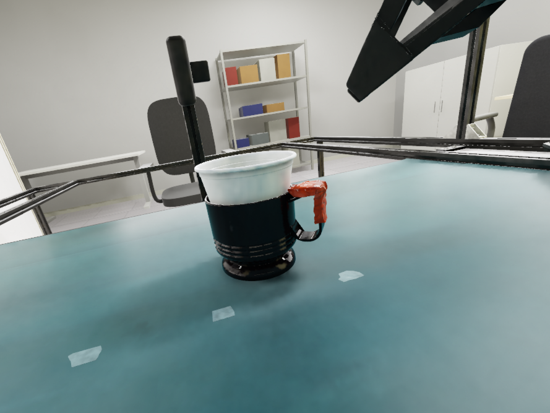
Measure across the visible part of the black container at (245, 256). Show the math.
True size ≈ 8.7 cm
Opposite edges: (214, 241), (324, 224)
Size in pixels = sqrt((324 - 214)^2 + (241 - 224)^2) = 111 px
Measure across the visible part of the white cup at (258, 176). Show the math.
True size ≈ 6.6 cm
Opposite edges: (203, 184), (291, 172)
Size in pixels = sqrt((291 - 203)^2 + (184 - 172)^2) = 89 px
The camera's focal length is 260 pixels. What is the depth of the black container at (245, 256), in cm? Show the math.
Depth = focal length * true size / size in pixels = 260 * 8.7 / 111 = 20.4 cm
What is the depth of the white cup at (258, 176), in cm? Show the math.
Depth = focal length * true size / size in pixels = 260 * 6.6 / 89 = 19.3 cm
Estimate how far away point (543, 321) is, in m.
0.134
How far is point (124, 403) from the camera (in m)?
0.127
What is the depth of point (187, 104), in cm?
41.4
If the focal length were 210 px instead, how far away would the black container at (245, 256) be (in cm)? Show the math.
Depth = focal length * true size / size in pixels = 210 * 8.7 / 111 = 16.5 cm
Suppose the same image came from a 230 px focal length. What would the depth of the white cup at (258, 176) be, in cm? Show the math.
Depth = focal length * true size / size in pixels = 230 * 6.6 / 89 = 17.1 cm
